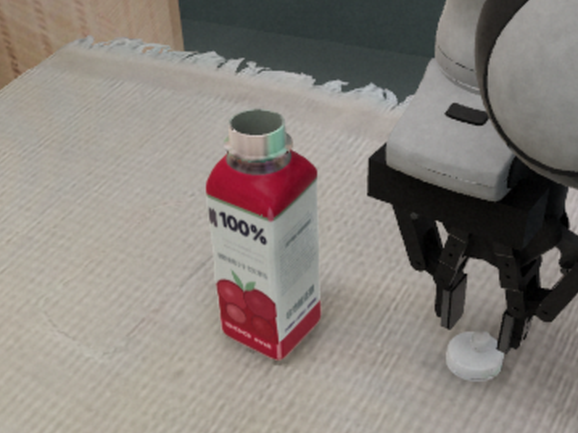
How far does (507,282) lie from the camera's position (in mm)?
554

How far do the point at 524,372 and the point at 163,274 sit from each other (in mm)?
291

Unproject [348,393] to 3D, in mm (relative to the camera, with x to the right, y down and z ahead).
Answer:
(42, 124, 616)

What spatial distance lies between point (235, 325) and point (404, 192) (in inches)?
8.29

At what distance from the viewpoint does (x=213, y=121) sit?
0.904 m

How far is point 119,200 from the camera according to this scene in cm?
80.6

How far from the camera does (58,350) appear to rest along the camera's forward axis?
0.658 meters

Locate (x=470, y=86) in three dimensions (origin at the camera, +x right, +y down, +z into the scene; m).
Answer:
(0.092, -0.066, 0.463)

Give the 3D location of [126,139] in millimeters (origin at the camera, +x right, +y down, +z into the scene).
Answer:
(-165, -78, 887)

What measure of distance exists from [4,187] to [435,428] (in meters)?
0.475

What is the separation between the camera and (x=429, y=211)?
477 millimetres

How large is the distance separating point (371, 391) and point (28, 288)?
0.978ft

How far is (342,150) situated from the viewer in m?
0.852

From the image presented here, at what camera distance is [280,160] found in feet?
1.831

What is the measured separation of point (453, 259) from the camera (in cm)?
57.1

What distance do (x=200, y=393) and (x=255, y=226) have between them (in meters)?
0.139

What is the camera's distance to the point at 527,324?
584 millimetres
